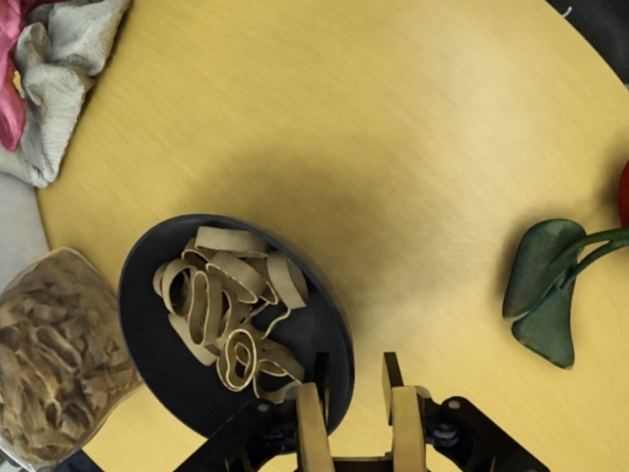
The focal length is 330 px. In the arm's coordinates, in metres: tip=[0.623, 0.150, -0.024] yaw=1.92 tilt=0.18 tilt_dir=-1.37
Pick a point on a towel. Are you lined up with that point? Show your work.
Towel: at (47, 72)
Where the gripper would land: (368, 322)
Gap right in the picture ≈ -0.266 m
Gap up in the picture ≈ 0.221 m
Picture right, in the arm's axes = (cos(yaw), sin(yaw)) = (cos(1.92), sin(1.92)) = (-0.342, 0.940)
Picture up, in the arm's axes = (-sin(yaw), cos(yaw)) = (-0.940, -0.342)
Move = gap right · picture right + gap up · picture up = -0.266 · (-0.342, 0.940) + 0.221 · (-0.940, -0.342) = (-0.117, -0.326) m
New position = tip + move = (0.623, 0.150) + (-0.117, -0.326) = (0.506, -0.176) m
Distance to move = √((-0.117)² + (-0.326)²) = 0.346 m
Lined up (within 0.02 m)? 0.346 ≥ 0.02, so no
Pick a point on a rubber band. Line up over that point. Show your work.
Rubber band: at (215, 310)
Where the gripper would land: (368, 322)
Gap right in the picture ≈ -0.098 m
Gap up in the picture ≈ 0.018 m
Picture right, in the arm's axes = (cos(yaw), sin(yaw)) = (cos(1.92), sin(1.92)) = (-0.342, 0.940)
Picture up, in the arm's axes = (-sin(yaw), cos(yaw)) = (-0.940, -0.342)
Move = gap right · picture right + gap up · picture up = -0.098 · (-0.342, 0.940) + 0.018 · (-0.940, -0.342) = (0.017, -0.098) m
New position = tip + move = (0.623, 0.150) + (0.017, -0.098) = (0.640, 0.052) m
Distance to move = √(0.017² + (-0.098)²) = 0.099 m
Lined up before moving (within 0.02 m)? 0.099 ≥ 0.02, so no
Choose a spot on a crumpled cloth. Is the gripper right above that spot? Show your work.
Crumpled cloth: at (16, 113)
Where the gripper would land: (368, 322)
Gap right in the picture ≈ -0.296 m
Gap up in the picture ≈ 0.191 m
Picture right, in the arm's axes = (cos(yaw), sin(yaw)) = (cos(1.92), sin(1.92)) = (-0.342, 0.940)
Picture up, in the arm's axes = (-sin(yaw), cos(yaw)) = (-0.940, -0.342)
Move = gap right · picture right + gap up · picture up = -0.296 · (-0.342, 0.940) + 0.191 · (-0.940, -0.342) = (-0.078, -0.344) m
New position = tip + move = (0.623, 0.150) + (-0.078, -0.344) = (0.545, -0.194) m
Distance to move = √((-0.078)² + (-0.344)²) = 0.353 m
Lined up (within 0.02 m)? 0.353 ≥ 0.02, so no
